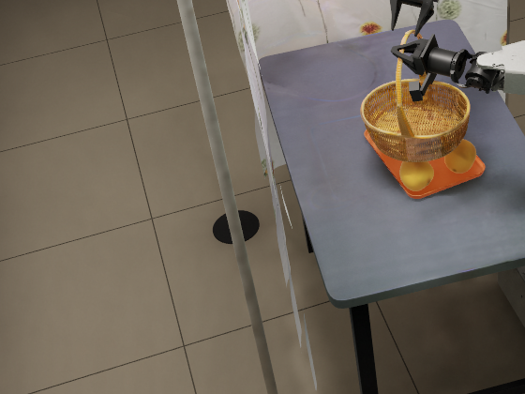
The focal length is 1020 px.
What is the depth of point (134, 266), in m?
3.385
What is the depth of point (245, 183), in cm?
366.9
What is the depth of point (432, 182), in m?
2.506
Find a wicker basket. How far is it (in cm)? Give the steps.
Location: (428, 142)
Endpoints: (368, 93), (461, 142)
Size in pixels = √((461 - 368)² + (142 - 93)²) = 105 px
Actual size ≈ 26.4 cm
Distance from the camera = focal length × actual size / size in pixels = 1020 × 26.4 / 105 = 256.5 cm
